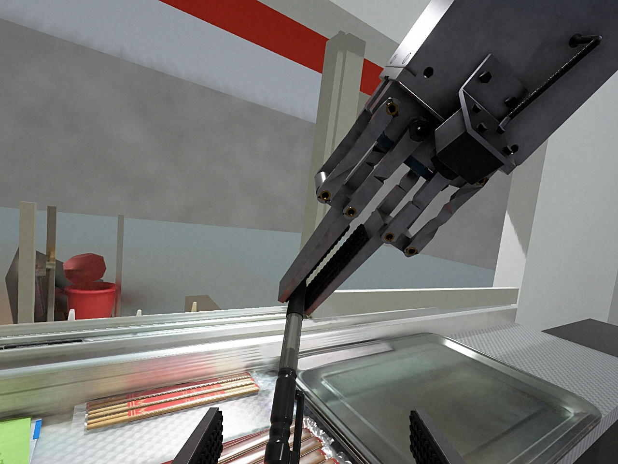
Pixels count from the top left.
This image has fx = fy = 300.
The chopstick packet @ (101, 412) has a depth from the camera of 32.8 centimetres.
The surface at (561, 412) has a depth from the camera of 44.9 centimetres.
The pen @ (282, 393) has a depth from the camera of 16.0 centimetres.
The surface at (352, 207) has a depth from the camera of 17.4 centimetres.
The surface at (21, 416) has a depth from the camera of 31.4 centimetres.
